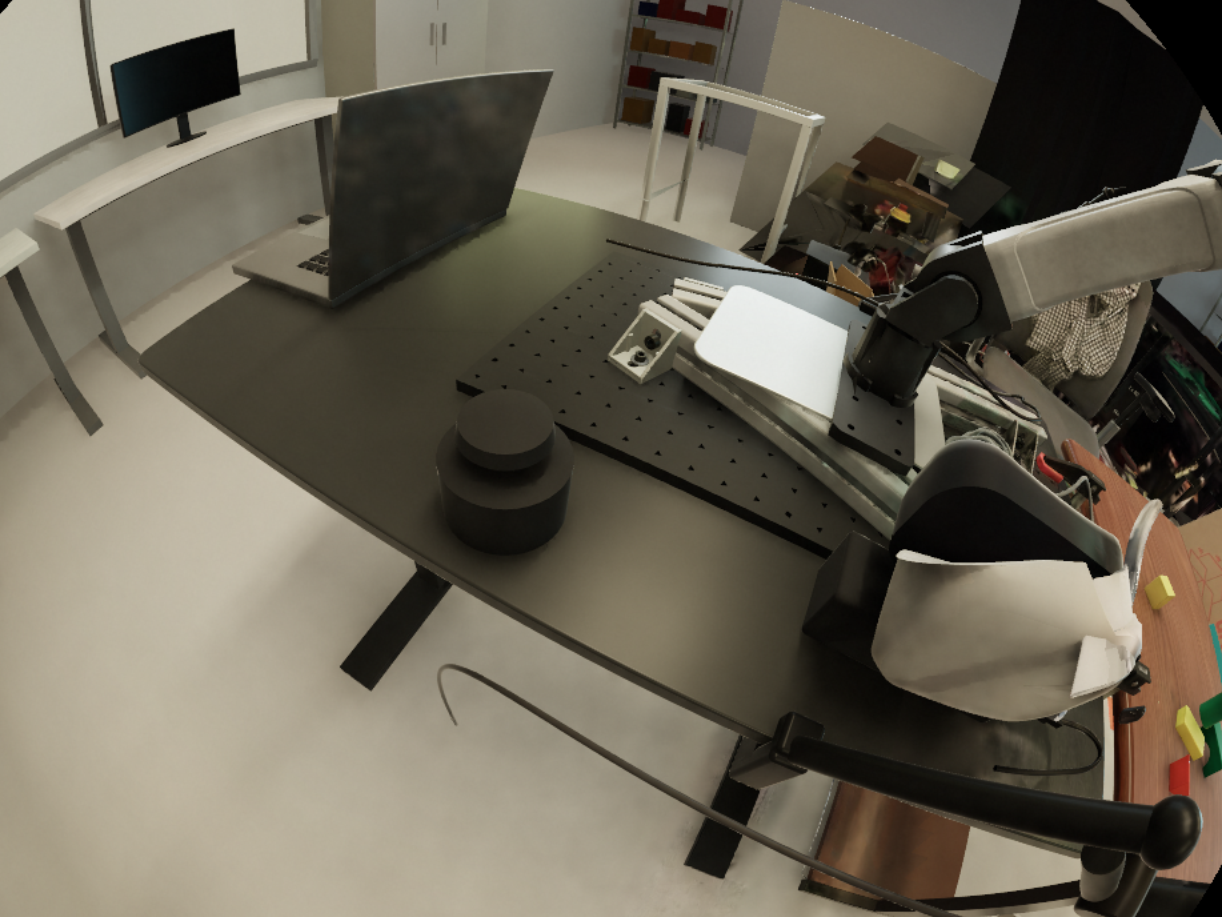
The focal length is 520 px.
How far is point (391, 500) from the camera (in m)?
0.322
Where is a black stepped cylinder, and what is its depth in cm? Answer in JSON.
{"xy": [477, 461], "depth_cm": 26.3}
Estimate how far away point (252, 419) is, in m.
0.356
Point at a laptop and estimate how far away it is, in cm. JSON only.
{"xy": [420, 160], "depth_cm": 40.7}
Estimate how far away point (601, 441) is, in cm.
35.8
